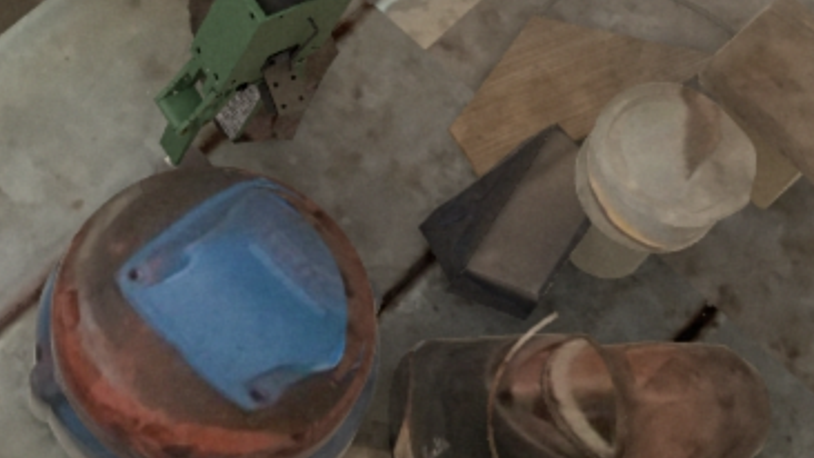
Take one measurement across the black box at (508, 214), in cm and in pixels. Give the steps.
Actual span ~ 10.0 cm
Endpoints: (480, 177), (556, 275)
Span in the image = sqrt((556 - 480)**2 + (275 - 177)**2) = 124 px
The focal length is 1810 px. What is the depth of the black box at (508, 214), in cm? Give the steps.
Distance from the camera = focal length * actual span / span in the image = 1810 * 10.0 / 124 = 146.0 cm
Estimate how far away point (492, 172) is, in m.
1.440
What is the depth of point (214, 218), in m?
1.314
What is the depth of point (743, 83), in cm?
141.3
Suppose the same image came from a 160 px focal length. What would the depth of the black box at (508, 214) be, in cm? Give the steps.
Distance from the camera = focal length * actual span / span in the image = 160 * 10.0 / 124 = 12.9 cm
